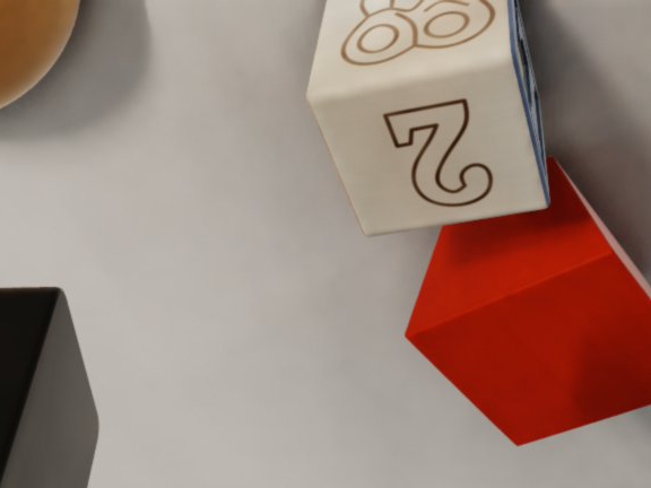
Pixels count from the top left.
**Need depth of the wooden block at (x=444, y=118) from the camera.
a. 133 mm
b. 219 mm
c. 360 mm
d. 592 mm**
a

**what is distance between the red block at (x=552, y=365) and the point at (x=359, y=312)
a. 6 mm
b. 12 mm
c. 26 mm
d. 56 mm**
d

**Distance, the wooden block at (x=444, y=118) to the point at (x=307, y=341)?
a. 152 mm
b. 99 mm**
b

**For this image, is the red block at (x=552, y=365) less than 90 mm away from the camera?
a. No
b. Yes**
a

